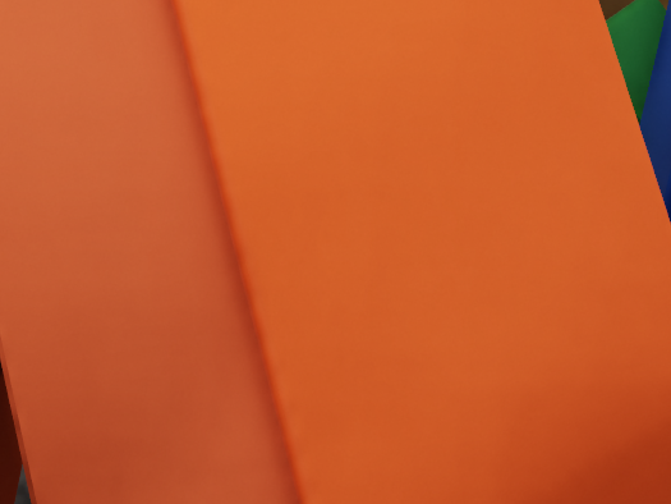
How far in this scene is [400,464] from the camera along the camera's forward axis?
9.5 cm

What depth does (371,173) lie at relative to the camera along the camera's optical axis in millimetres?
99

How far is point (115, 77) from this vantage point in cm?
9.7

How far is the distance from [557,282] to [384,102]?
0.021 meters

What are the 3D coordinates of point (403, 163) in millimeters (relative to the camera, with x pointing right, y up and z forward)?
(6, 8, 100)

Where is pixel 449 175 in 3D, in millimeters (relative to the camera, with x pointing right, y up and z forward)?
(10, 7, 101)

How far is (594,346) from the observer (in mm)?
101

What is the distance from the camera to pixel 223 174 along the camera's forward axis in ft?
0.316

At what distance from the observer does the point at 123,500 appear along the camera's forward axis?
91mm

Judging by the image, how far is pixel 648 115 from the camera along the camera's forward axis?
22.7 cm

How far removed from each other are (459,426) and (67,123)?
41mm

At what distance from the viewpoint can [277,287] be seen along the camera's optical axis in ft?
0.313

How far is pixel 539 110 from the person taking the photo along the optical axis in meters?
0.104

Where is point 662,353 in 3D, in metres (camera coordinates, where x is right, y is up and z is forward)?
(0.028, -0.009, 0.103)
